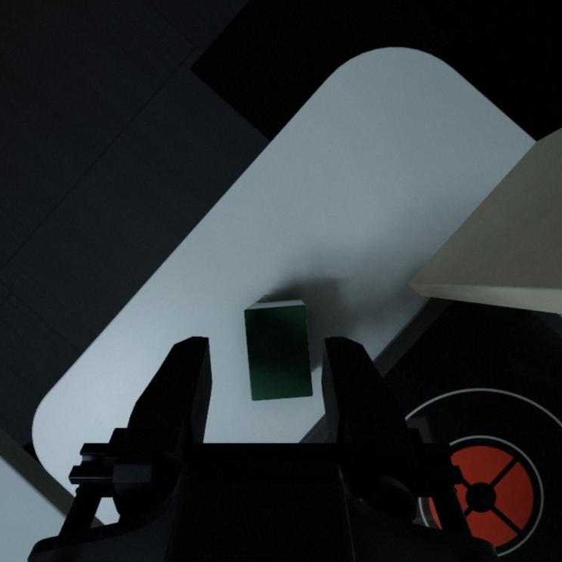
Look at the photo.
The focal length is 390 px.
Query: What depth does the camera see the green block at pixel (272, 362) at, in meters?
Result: 0.16 meters
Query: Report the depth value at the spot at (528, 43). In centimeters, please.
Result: 73 centimeters
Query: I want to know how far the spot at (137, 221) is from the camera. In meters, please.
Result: 0.76 meters
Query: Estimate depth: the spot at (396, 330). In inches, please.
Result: 8 inches
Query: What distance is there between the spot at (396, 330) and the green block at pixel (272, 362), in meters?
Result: 0.07 meters
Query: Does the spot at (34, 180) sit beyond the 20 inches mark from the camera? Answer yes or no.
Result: yes
